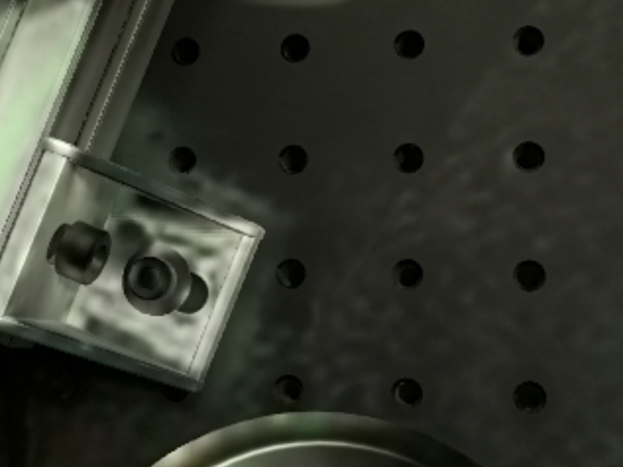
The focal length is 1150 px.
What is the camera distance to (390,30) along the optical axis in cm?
25.5

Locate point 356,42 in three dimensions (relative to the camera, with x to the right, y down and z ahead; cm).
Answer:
(1.0, -4.3, 25.6)

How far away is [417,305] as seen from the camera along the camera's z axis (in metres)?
0.247

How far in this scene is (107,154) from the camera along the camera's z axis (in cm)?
25.6

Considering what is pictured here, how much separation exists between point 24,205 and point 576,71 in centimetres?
11.9

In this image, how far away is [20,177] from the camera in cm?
22.2

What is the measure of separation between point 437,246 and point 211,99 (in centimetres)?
6.1

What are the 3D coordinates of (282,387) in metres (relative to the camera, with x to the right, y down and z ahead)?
(-0.007, 0.034, 0.255)

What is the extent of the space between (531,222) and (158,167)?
0.083 metres

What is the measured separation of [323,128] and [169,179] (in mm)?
37

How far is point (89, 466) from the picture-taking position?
0.254 m

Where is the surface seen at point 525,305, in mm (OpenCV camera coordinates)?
(45, 15, 244)

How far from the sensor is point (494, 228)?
0.247 metres

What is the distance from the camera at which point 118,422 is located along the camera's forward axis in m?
0.254

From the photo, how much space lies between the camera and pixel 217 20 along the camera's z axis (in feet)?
0.856

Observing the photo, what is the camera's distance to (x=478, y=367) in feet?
0.801
